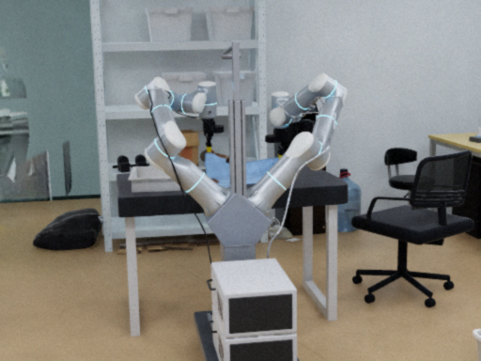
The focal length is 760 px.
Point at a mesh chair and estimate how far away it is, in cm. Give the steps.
Location: (402, 223)
Edges: (364, 230), (472, 229)
Apparent size = √((472 - 364)² + (230 - 229)²) = 108 px
True size ≈ 61.5 cm
Distance from the camera = focal length · true size / apparent size = 760 · 61.5 / 108 = 432.8 cm
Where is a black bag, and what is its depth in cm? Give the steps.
Location: (55, 239)
Edges: (35, 236), (101, 225)
Apparent size = √((101 - 35)² + (236 - 225)²) = 67 px
True size ≈ 51.3 cm
Distance from the camera = focal length · true size / apparent size = 760 · 51.3 / 67 = 581.9 cm
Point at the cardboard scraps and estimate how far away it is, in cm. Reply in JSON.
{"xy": [184, 243], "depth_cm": 566.8}
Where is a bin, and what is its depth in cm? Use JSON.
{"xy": [233, 19], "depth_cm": 543.9}
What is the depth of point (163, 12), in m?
5.331
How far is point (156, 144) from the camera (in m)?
3.426
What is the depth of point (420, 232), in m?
4.128
